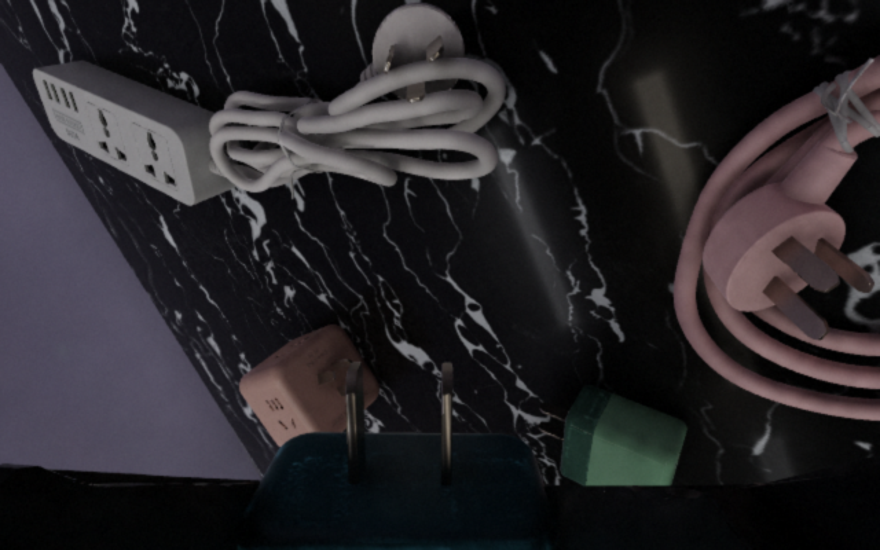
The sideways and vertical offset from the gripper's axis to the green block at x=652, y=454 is 9.0 cm to the right and 7.8 cm down.
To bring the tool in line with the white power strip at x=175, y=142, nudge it left.
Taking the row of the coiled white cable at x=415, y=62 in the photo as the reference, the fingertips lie below it.
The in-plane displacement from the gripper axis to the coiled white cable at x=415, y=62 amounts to 0.3 cm to the left and 6.7 cm up.
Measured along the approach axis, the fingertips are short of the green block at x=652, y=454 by 10.3 cm.
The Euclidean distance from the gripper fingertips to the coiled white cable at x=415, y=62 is 13.9 cm.
